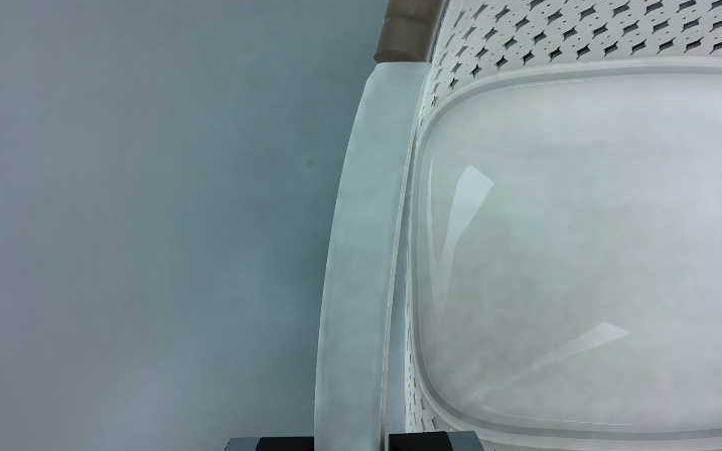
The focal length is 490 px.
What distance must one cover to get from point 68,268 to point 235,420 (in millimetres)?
112

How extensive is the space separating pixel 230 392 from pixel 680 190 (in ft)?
0.788

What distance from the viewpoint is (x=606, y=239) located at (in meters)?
0.231

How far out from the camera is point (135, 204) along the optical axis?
0.785ft

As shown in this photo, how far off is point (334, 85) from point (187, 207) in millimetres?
93

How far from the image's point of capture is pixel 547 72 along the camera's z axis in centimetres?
22.9

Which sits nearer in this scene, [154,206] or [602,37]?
[602,37]

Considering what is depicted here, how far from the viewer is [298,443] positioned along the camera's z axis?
0.255 feet

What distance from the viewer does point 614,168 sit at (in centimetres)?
23.0

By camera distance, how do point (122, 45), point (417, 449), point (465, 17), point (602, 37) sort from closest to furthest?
1. point (417, 449)
2. point (465, 17)
3. point (602, 37)
4. point (122, 45)

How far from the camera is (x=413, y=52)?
0.082m

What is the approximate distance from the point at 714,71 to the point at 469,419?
20.5 centimetres

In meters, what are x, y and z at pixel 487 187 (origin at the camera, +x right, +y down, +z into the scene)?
(0.061, -0.018, 0.232)

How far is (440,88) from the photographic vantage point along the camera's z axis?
206 mm

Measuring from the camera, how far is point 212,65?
235mm

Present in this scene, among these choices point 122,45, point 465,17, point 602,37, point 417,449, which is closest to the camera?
point 417,449

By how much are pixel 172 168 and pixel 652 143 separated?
23.0cm

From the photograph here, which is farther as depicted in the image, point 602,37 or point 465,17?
point 602,37

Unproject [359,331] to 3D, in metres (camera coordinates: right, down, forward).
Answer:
(0.000, 0.015, 0.071)

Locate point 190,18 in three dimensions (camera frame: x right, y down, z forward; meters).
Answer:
(-0.081, -0.098, 0.233)

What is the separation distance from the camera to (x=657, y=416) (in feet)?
0.803

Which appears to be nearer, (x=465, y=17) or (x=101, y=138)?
(x=465, y=17)

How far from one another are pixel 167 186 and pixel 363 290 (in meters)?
0.194
